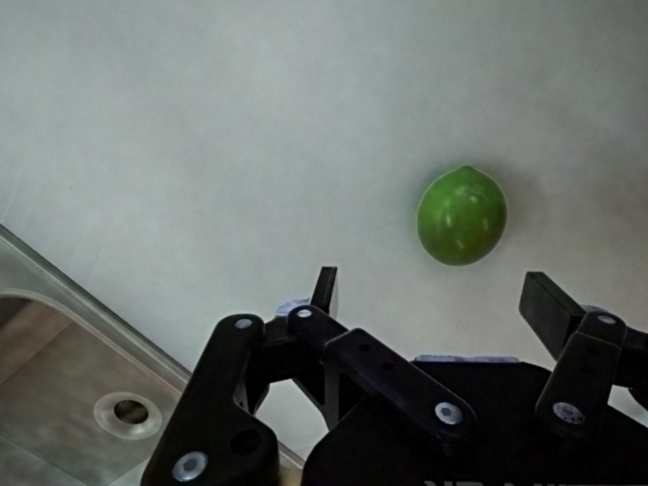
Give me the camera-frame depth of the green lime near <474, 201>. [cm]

Roughly 19.2 centimeters.

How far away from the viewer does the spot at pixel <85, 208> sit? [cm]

Around 27.3 centimeters.

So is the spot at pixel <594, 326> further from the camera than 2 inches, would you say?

yes

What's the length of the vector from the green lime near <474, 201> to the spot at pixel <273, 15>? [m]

It's about 0.161 meters.

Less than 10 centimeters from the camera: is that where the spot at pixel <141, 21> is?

no

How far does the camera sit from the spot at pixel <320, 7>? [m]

Estimated at 0.213 meters.

